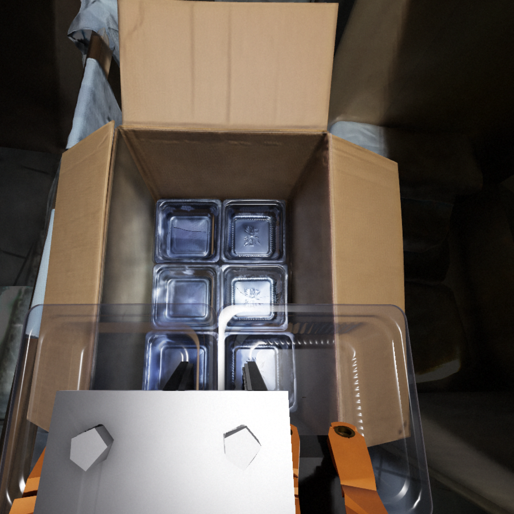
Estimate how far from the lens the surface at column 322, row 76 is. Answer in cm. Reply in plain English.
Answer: The camera is 30.0 cm from the surface at column 322, row 76.
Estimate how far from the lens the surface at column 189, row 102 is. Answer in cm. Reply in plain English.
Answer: The camera is 31.1 cm from the surface at column 189, row 102.
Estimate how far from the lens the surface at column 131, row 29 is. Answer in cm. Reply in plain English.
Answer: The camera is 29.3 cm from the surface at column 131, row 29.
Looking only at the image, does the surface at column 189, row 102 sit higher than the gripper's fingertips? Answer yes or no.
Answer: Yes.
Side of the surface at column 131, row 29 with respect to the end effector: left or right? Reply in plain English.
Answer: Going by the photo, left.
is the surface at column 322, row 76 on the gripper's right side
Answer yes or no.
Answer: Yes.
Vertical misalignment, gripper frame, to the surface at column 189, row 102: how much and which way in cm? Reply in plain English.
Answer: Moving 23.9 cm up aligns it.
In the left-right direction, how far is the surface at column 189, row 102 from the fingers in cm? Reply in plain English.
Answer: Around 3.7 cm to the left.
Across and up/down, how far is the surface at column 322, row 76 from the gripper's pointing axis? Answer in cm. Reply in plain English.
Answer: Aligning the claw with the surface at column 322, row 76 in the gripper's frame takes 10.5 cm to the right and 26.1 cm up.
